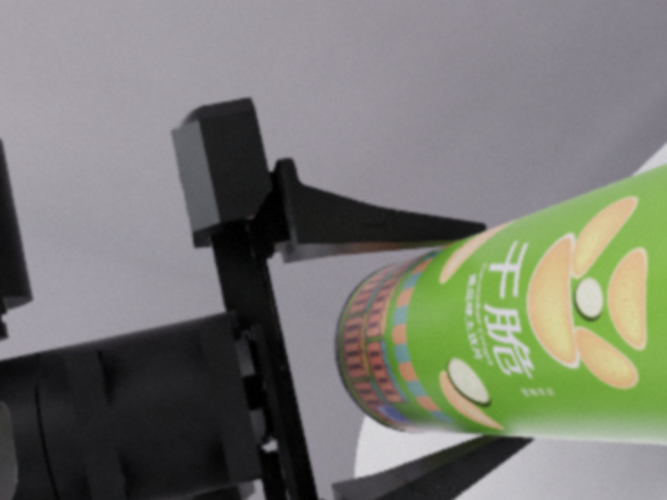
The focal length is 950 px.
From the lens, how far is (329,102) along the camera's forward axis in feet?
2.882

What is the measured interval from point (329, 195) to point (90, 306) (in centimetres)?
92.7

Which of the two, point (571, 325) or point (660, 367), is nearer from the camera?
point (660, 367)

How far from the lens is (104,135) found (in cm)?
92.6

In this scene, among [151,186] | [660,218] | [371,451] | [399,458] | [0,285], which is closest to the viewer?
[660,218]

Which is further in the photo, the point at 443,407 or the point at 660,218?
the point at 443,407

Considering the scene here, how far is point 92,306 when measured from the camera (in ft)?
3.862

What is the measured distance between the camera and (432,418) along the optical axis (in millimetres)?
316

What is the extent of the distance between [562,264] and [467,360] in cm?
5.5

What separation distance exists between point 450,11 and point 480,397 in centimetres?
57.4

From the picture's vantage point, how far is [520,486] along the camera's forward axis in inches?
17.87

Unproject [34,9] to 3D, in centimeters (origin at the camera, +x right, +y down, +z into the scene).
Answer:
(-25.3, -20.3, 80.2)

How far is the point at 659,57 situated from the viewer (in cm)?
82.0

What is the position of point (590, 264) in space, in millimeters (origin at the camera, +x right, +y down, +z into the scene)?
(57, 3, 209)

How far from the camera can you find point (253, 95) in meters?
0.875

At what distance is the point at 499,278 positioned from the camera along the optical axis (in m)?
0.249

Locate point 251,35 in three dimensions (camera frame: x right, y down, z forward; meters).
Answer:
(-0.070, -0.184, 0.817)

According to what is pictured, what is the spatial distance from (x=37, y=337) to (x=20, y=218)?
0.260m

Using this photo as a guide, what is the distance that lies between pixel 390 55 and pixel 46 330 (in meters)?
0.643

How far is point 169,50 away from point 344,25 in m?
0.157

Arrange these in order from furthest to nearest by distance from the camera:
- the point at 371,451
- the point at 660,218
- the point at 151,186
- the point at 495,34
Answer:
the point at 151,186
the point at 495,34
the point at 371,451
the point at 660,218

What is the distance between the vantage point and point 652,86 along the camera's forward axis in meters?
0.848

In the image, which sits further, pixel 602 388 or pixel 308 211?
pixel 308 211
